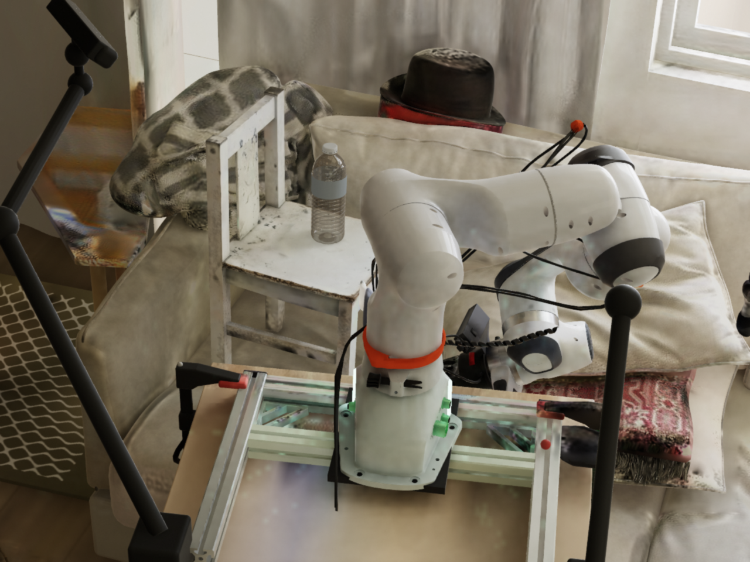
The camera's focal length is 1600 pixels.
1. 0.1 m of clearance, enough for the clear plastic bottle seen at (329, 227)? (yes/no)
Yes
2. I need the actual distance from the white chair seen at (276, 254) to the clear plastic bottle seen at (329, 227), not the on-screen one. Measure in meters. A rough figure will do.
0.1 m
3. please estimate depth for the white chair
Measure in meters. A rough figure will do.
3.0 m
